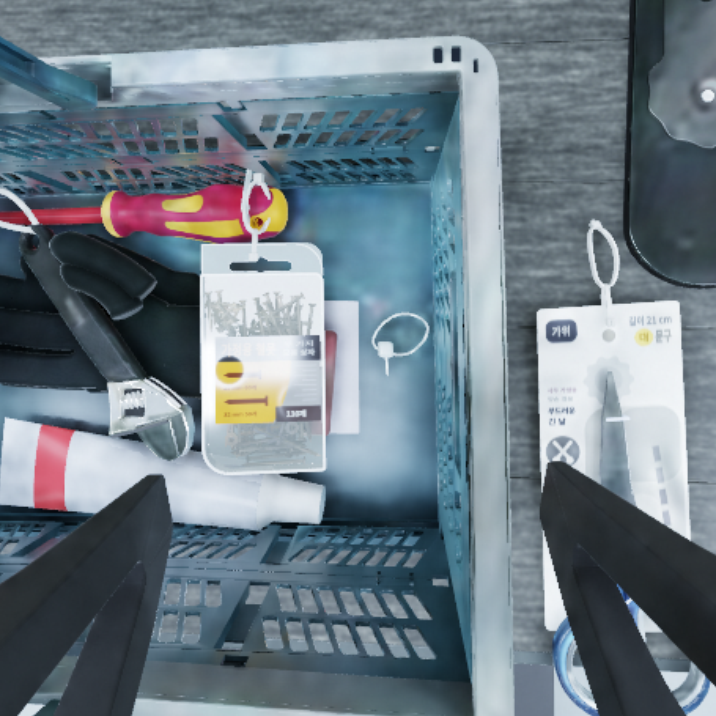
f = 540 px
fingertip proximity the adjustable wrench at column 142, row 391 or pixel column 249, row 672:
Pixel column 249, row 672
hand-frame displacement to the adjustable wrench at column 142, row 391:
Left: 10.6 centimetres / down: 8.4 centimetres / forward: 15.9 centimetres
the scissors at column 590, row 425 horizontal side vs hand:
Right
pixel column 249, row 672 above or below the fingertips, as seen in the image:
Below
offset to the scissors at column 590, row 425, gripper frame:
Right: 12.8 centimetres / down: 10.3 centimetres / forward: 14.7 centimetres
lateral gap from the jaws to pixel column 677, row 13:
Right: 18.2 centimetres
